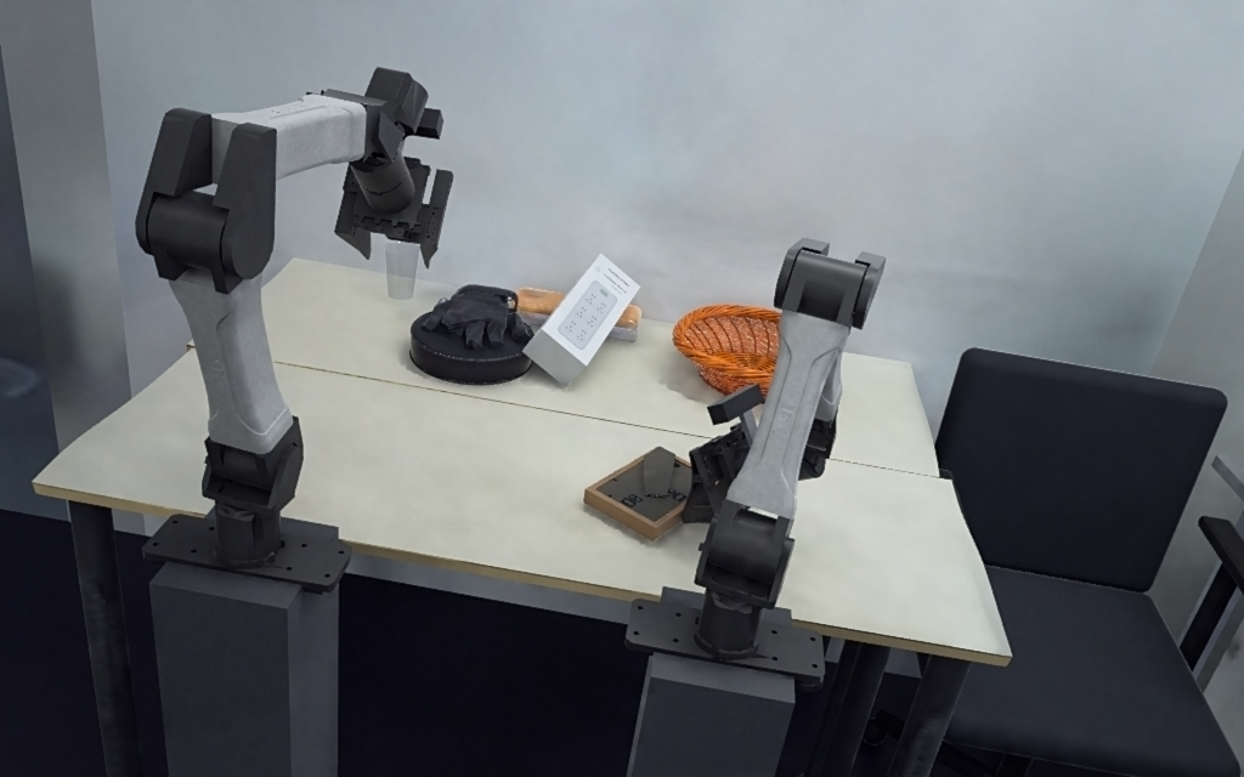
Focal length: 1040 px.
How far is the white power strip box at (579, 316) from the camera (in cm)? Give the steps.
Real span ≈ 9.7 cm
Edges: (560, 302), (606, 338)
Span in the image = √((606 - 560)² + (338 - 302)²) = 58 px
Depth = focal length · real span / span in the image = 1040 · 9.7 / 58 = 173.9 cm
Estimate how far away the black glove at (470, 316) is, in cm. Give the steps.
Real span ≈ 14.9 cm
Edges: (430, 316), (519, 316)
Span in the image = 519 - 430 = 89 px
Depth = focal length · real span / span in the image = 1040 · 14.9 / 89 = 174.1 cm
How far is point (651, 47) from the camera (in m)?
1.79
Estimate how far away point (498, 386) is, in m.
1.69
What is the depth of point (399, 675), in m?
2.14
